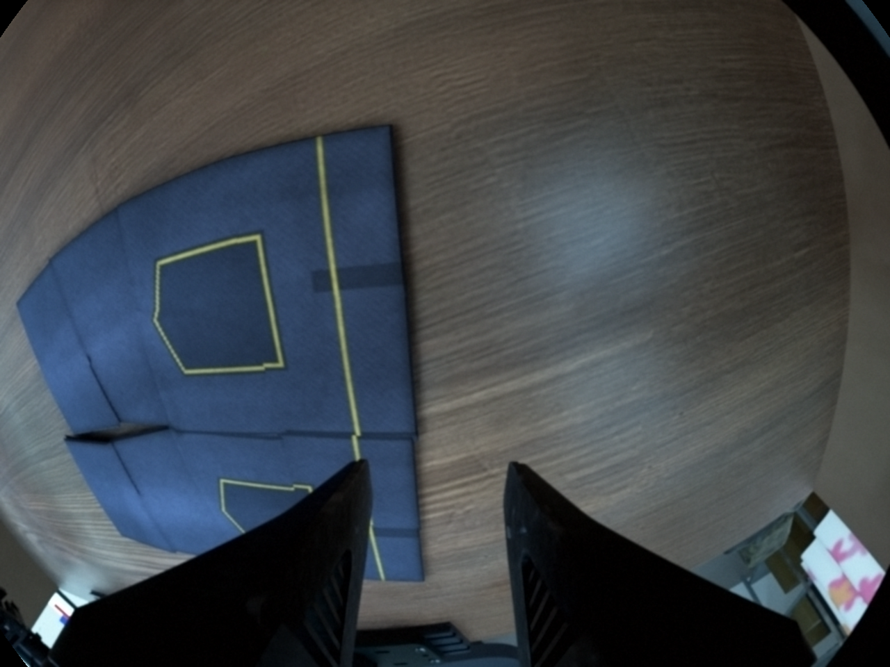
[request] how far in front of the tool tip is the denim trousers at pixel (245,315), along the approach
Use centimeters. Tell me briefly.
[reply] 7.7cm in the pointing direction.
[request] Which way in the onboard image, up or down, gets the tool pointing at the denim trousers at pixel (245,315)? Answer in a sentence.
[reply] It has to go up to point at the denim trousers at pixel (245,315).
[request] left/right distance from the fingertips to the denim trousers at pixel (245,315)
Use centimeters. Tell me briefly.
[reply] Probably 9.1cm to the left.
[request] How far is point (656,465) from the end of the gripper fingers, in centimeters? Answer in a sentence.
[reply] The fingertips are 17.4cm from point (656,465).
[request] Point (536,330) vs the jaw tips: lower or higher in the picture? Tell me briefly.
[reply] In the picture, point (536,330) appears higher than the jaw tips.
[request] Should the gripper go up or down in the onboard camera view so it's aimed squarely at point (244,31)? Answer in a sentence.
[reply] The gripper should go up.
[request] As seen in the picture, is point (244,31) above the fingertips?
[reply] Yes.
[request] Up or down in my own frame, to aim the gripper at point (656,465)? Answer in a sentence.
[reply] To aim directly at point (656,465), the end effector must shift, in its own frame, down.
